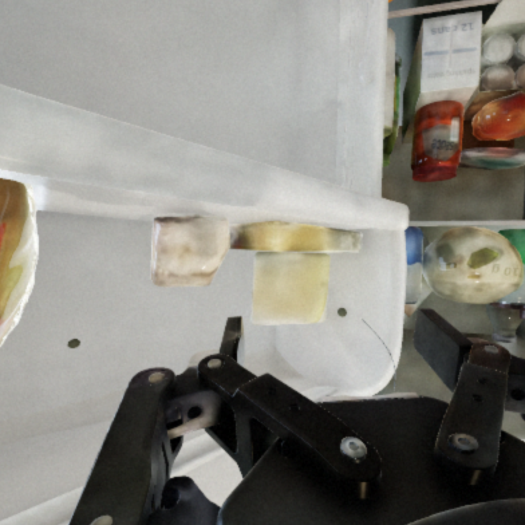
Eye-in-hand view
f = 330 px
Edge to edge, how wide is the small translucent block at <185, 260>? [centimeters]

It measures about 4.1 cm.

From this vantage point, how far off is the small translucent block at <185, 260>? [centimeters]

That's 17.7 cm.

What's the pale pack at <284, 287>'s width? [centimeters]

Approximately 4.4 cm.

